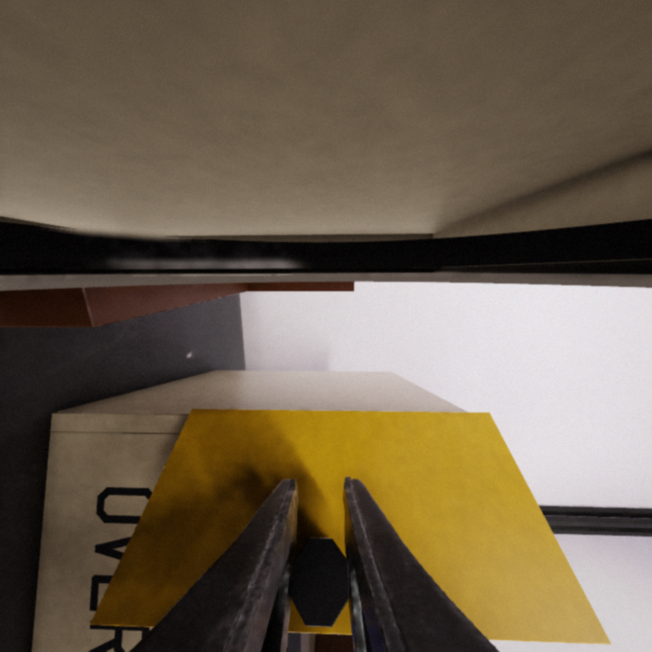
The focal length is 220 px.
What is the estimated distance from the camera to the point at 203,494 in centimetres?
8.5

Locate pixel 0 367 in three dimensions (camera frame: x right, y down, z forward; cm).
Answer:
(-15.1, 1.9, 10.0)

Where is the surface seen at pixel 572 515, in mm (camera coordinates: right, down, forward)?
(473, 364, 416)

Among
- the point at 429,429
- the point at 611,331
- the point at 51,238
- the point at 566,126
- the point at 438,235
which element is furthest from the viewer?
the point at 611,331

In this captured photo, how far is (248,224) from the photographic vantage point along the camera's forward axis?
104mm

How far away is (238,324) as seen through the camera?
0.356 m

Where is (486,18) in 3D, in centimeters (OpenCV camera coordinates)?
(1.5, -2.8, 2.0)

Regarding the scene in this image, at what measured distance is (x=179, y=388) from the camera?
0.588 ft

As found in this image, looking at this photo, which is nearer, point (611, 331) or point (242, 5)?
point (242, 5)

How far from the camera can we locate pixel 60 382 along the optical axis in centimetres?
12.3

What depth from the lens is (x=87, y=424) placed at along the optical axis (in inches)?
4.63

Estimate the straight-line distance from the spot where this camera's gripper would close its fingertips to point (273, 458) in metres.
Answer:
0.031

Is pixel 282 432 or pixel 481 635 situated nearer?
pixel 481 635

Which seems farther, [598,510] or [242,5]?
[598,510]

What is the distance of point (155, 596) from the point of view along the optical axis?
0.067m

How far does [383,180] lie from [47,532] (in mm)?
225

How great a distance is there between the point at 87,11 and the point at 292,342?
14.59 inches

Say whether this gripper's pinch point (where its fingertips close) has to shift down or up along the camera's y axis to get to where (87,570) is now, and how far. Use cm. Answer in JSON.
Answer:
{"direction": "down", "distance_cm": 7.2}

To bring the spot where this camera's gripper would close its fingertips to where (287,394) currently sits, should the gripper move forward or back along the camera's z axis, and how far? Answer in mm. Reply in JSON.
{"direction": "forward", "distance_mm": 91}

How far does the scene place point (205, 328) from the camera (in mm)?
265

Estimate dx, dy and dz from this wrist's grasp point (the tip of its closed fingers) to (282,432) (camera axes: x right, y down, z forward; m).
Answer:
(-0.019, -0.006, 0.031)

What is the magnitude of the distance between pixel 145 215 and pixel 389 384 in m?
0.198

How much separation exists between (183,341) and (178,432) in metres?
0.135

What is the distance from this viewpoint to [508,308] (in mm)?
362

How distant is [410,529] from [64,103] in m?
0.130

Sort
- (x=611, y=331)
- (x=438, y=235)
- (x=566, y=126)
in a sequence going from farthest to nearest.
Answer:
(x=611, y=331) > (x=438, y=235) > (x=566, y=126)
